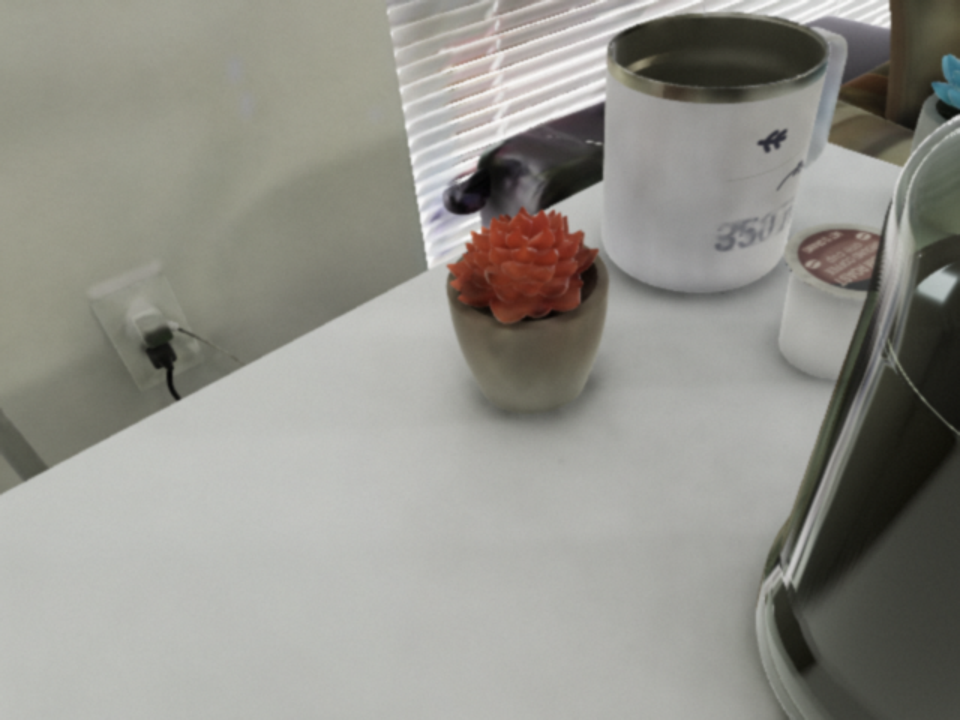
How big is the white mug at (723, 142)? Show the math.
Actual span ≈ 12.8 cm
Edges: (720, 290), (727, 12)
Span in the image = √((727 - 720)² + (290 - 12)²) = 278 px
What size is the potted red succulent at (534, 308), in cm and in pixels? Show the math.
Actual span ≈ 7.7 cm
Edges: (498, 219), (571, 401)
Span in the image = √((571 - 498)² + (401 - 219)²) = 196 px
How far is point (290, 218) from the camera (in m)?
0.747
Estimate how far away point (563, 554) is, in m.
0.242
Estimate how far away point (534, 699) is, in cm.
20.8
